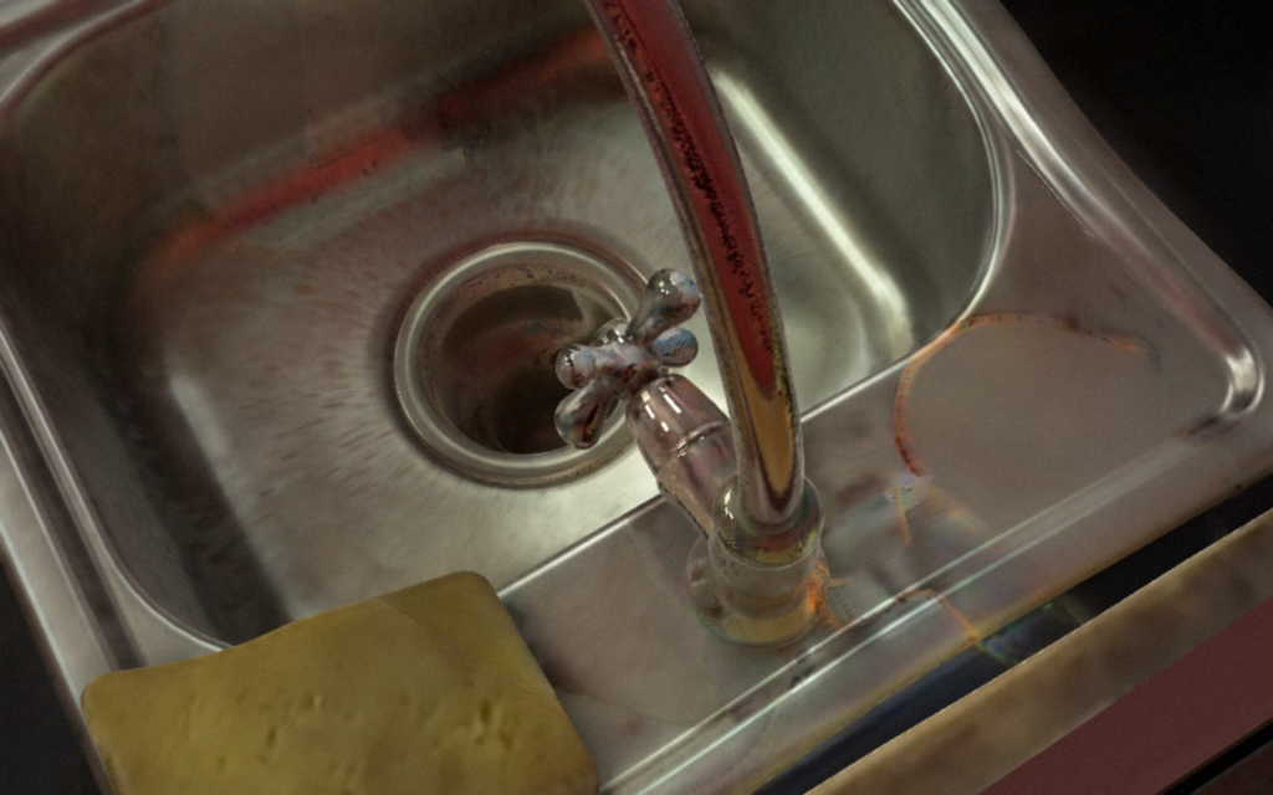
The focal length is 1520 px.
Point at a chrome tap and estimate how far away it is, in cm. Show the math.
Position in the image: (787, 568)
Edges: (698, 387), (787, 644)
Size in the image = sqrt((787 - 698)^2 + (644 - 387)^2) = 272 px
True size ≈ 7.9 cm
Distance = focal length * true size / size in the image = 1520 * 7.9 / 272 = 44.1 cm
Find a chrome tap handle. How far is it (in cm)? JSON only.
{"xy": [611, 370], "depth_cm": 43.9}
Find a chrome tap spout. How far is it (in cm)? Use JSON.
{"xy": [749, 307], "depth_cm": 32.6}
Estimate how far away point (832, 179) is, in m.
0.64
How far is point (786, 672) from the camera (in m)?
0.44
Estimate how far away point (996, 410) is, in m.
0.48
